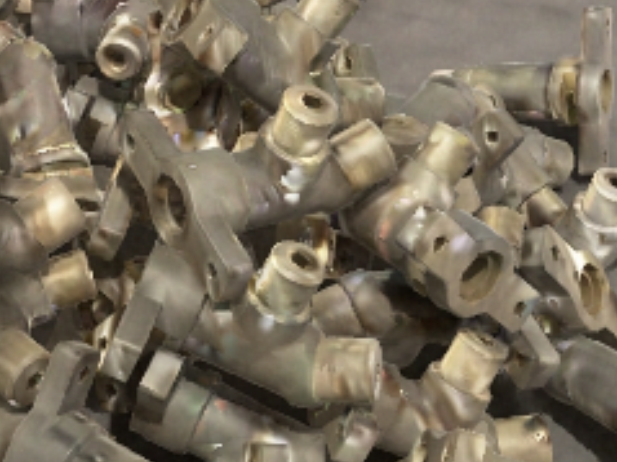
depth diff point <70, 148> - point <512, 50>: -10.7 centimeters
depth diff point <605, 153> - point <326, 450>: 8.3 centimeters
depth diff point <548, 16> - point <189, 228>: 15.5 centimeters
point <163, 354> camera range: 22.8 centimeters
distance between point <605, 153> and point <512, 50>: 5.3 centimeters
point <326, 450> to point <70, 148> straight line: 7.1 centimeters
